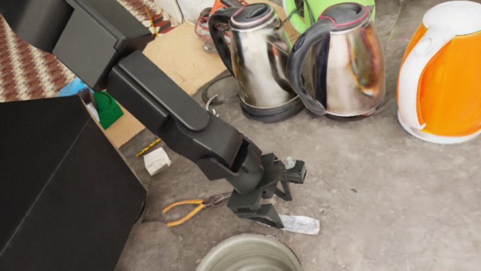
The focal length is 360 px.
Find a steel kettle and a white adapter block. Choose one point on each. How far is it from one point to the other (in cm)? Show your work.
Steel kettle: at (348, 91), depth ≈ 71.1 cm
White adapter block: at (156, 159), depth ≈ 79.6 cm
Offset across the image ≈ 42.0 cm
Depth offset = 79.6 − 71.1 = 8.5 cm
Distance = √(offset across the image² + depth offset²) = √(42.0² + 8.5²) = 42.9 cm
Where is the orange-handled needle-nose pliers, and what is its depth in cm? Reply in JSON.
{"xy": [206, 203], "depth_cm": 70.3}
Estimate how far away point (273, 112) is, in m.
0.812
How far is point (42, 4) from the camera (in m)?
0.480
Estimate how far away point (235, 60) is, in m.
0.770
